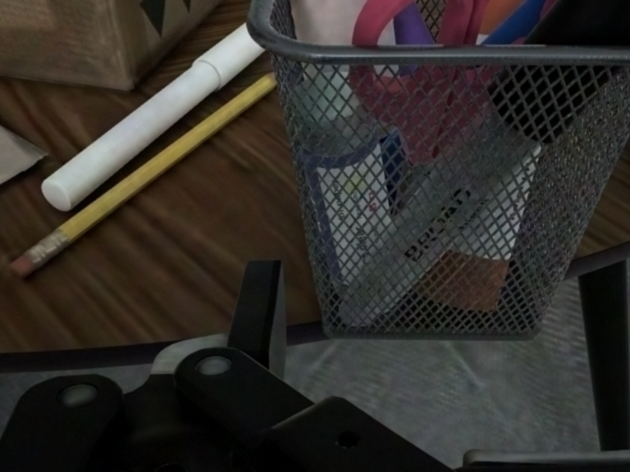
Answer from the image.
**Please give distance of the point at (504,55) from the white stick at pixel (58,188).**
18.8 centimeters

**Report the depth value at the white stick at pixel (58,188).**
28.5 centimeters

**Tell me if the mesh pen bin at pixel (404,326) is nearer to the camera than 10 centimeters. Reply YES or NO.**
NO

**Quick sanity check: the point at (504,55) more than 30 centimeters out from the camera? Reply YES or NO.**
NO

**How much distance separates the camera from the point at (22,322)?**
25.1 centimeters

**The point at (65,240) is how far from the camera?**
27.4 centimeters

**What's farther from the viewpoint: the point at (74,129) or the point at (249,421)?**
the point at (74,129)

**farther from camera: the point at (624,374) than the point at (246,283)? Reply YES or NO.**
YES

